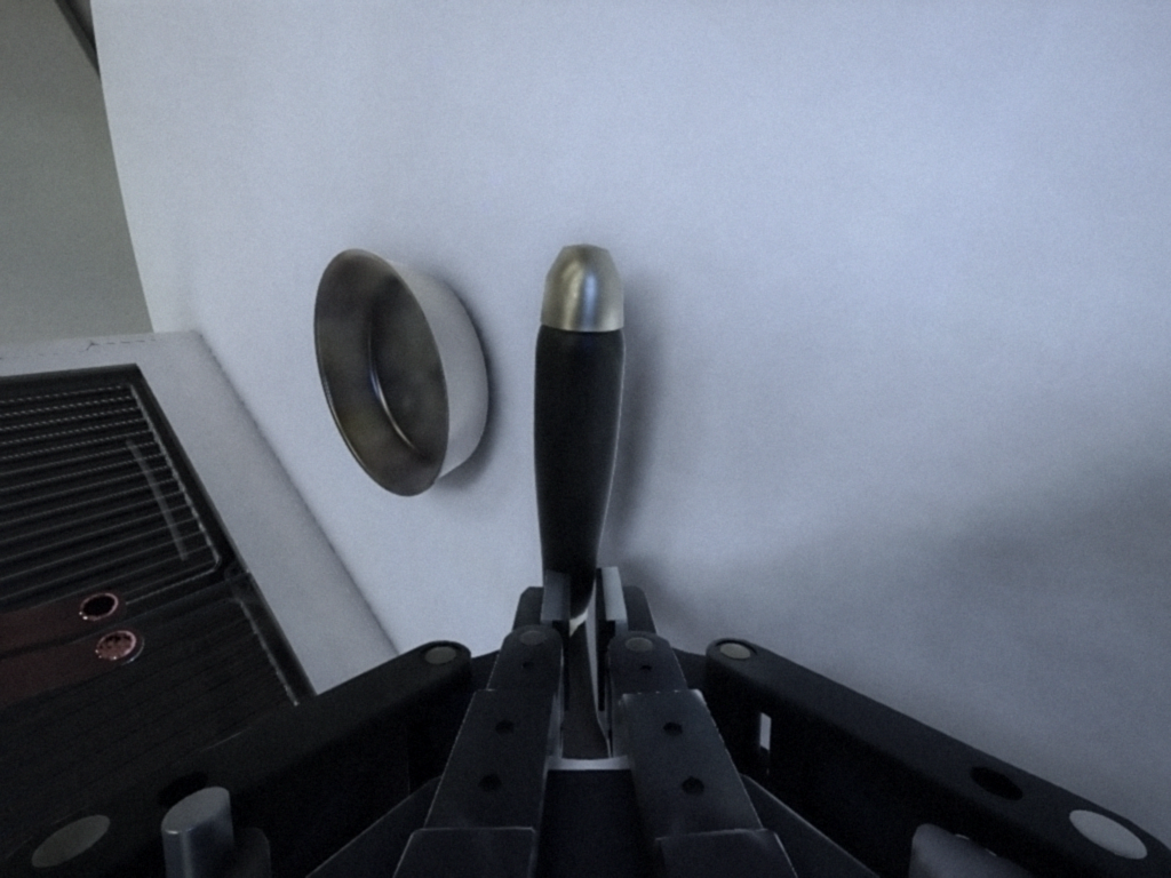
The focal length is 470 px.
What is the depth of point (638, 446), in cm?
14.2
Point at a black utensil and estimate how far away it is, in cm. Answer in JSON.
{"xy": [590, 304], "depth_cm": 9.9}
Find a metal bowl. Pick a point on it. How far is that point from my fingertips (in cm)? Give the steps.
Where the fingertips would meet: at (584, 593), depth ≈ 14.0 cm
Metal bowl: at (398, 367), depth ≈ 21.0 cm
Ahead = object depth - fingertip depth = 21.0 - 14.0 = 7.0 cm
Right of the fingertips ≈ -8.3 cm
Down from the fingertips ≈ -7.8 cm
Straight-line distance = sqrt(ahead^2 + right^2 + down^2) = sqrt(7.0^2 + (-8.3)^2 + (-7.8)^2) = 13.4 cm
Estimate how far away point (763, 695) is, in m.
0.078
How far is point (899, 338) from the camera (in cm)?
9.5
